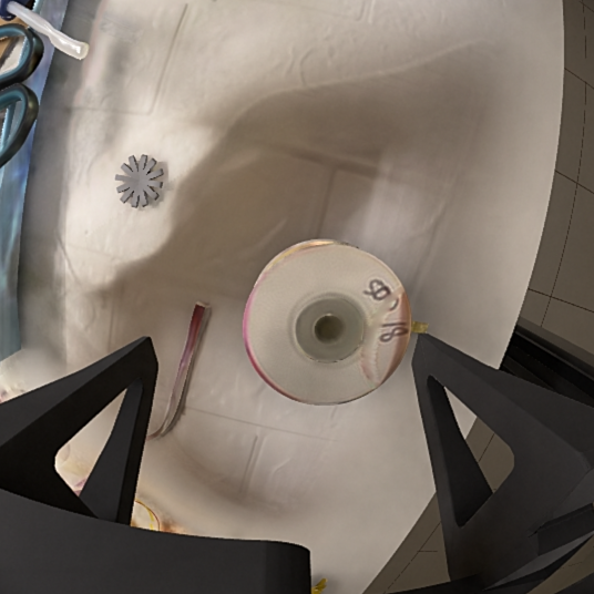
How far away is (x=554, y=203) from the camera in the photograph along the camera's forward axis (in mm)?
908

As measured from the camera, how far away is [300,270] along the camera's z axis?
136 millimetres

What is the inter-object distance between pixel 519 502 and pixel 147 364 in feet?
0.360

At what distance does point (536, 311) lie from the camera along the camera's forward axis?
0.988 metres

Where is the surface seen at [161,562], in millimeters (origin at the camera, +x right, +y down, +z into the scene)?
(-16, 33, 33)

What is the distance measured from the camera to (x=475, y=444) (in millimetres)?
1097

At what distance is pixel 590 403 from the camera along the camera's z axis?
27.9cm

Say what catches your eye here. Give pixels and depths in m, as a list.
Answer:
- ribbon spool [309,308]: 0.141 m
- ribbon scrap [181,374]: 0.203 m

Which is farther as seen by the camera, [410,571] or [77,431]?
[410,571]

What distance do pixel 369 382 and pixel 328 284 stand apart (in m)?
0.047

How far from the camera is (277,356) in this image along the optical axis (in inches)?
5.68

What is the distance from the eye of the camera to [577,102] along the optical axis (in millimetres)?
827

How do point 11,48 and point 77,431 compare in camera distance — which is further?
point 11,48

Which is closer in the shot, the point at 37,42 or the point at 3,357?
the point at 37,42

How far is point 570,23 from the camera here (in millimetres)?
752

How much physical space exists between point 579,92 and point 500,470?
4.610ft

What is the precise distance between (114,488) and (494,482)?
4.995 feet

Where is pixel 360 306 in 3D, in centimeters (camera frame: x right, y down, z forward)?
(2.5, 0.4, 14.0)
